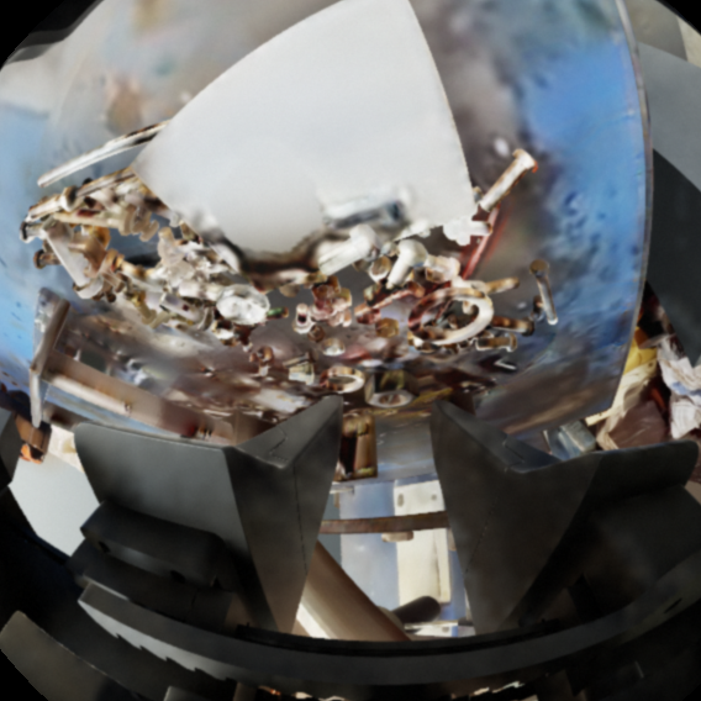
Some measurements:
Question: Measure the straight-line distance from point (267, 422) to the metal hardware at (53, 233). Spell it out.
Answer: Twelve centimetres

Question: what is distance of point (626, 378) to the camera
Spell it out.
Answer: Eighty-two centimetres

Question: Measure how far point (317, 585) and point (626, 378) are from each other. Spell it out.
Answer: One hundred twenty-one centimetres

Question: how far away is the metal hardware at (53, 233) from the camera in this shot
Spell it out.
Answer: Five centimetres

